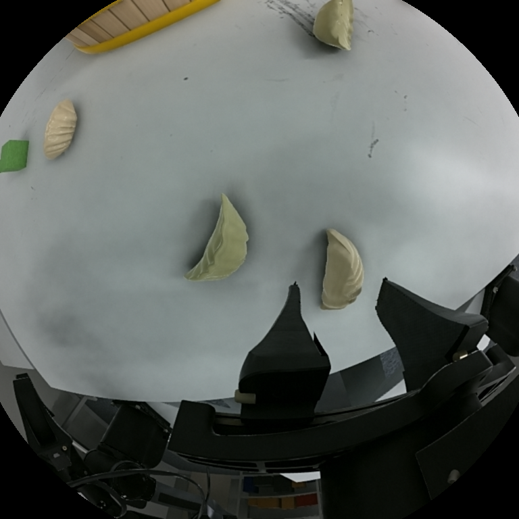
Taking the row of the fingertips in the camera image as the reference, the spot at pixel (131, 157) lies above it.
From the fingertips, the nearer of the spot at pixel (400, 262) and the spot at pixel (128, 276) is the spot at pixel (400, 262).
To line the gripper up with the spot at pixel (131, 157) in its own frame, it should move 14 centimetres left and 9 centimetres up.
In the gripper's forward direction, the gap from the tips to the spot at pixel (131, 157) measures 3 centimetres.
